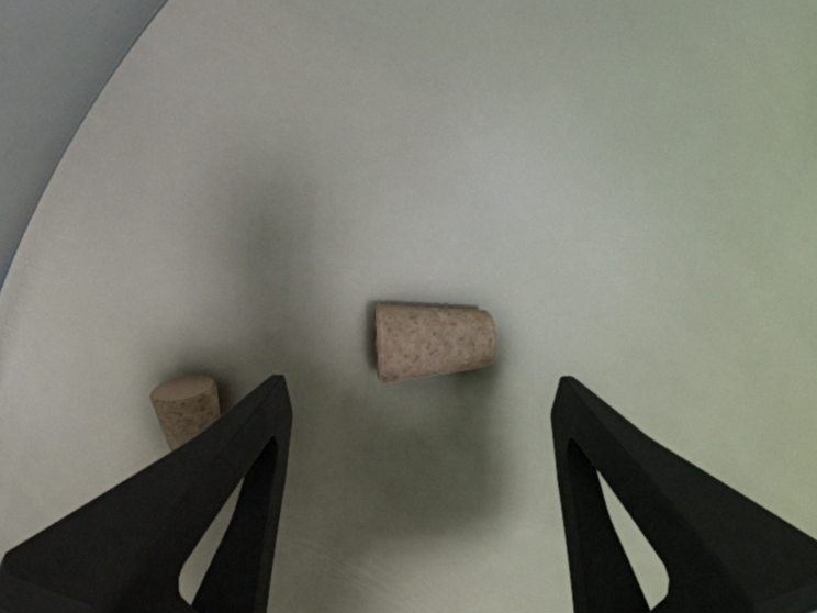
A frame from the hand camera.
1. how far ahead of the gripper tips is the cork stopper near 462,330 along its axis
About 2.4 centimeters.
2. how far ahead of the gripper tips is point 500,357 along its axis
About 3.4 centimeters.
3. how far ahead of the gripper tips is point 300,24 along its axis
About 8.0 centimeters.
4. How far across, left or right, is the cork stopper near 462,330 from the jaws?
Maybe 1.1 centimeters to the right.
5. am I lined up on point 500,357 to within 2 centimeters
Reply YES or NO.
NO.
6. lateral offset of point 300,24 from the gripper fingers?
Probably 4.0 centimeters to the left.
